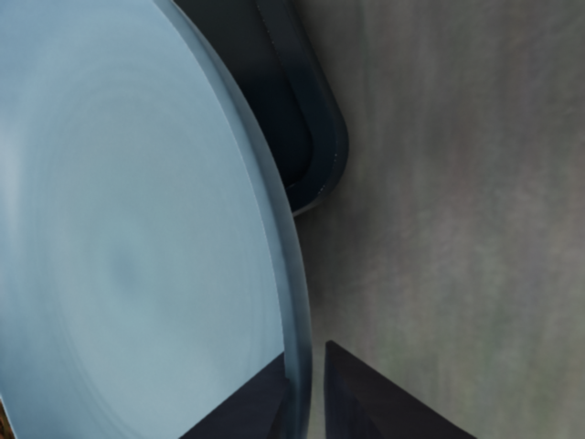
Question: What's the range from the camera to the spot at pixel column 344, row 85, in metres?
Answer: approx. 0.130 metres

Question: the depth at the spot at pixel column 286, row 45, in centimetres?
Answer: approx. 13.1 centimetres

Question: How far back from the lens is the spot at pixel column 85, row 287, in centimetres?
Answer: approx. 16.2 centimetres

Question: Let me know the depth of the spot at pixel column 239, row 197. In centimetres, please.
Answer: approx. 9.8 centimetres

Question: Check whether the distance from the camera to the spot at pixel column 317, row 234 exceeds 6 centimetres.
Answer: yes

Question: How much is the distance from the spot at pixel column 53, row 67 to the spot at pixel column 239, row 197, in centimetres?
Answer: approx. 10.6 centimetres

